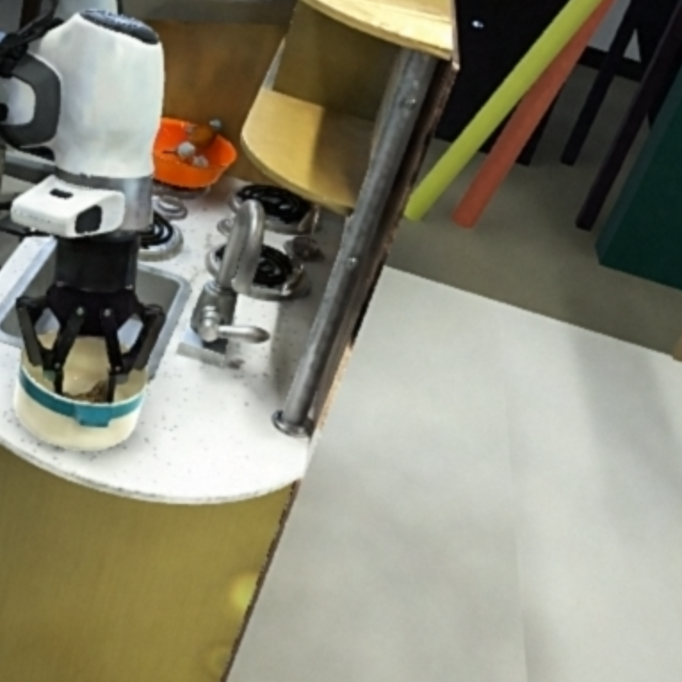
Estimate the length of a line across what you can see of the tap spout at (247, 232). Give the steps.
Physical size: about 9.0 cm
Edges: (232, 286), (257, 201)
Size in pixels = sqrt((257 - 232)^2 + (286 - 201)^2) = 89 px
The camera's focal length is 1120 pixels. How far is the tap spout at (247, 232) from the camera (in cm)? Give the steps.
Distance = focal length * physical size / size in pixels = 1120 * 9.0 / 89 = 113.3 cm
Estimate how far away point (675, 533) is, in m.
2.188
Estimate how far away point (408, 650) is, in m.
1.738
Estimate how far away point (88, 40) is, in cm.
91.9
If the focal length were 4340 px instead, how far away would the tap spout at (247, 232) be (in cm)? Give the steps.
Distance = focal length * physical size / size in pixels = 4340 * 9.0 / 89 = 438.9 cm
